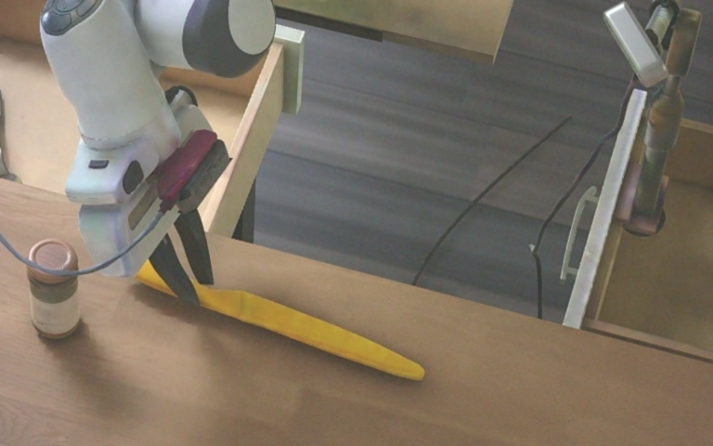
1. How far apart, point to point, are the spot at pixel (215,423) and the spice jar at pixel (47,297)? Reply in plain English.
About 0.2 meters.
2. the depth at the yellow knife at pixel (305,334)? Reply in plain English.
It's 2.7 meters away.
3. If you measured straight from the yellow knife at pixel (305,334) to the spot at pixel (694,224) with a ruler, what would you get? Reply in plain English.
Around 0.6 meters, point to point.
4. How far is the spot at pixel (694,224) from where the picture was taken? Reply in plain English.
The depth is 3.1 meters.
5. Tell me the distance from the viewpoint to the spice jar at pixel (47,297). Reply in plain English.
2.6 meters, roughly.
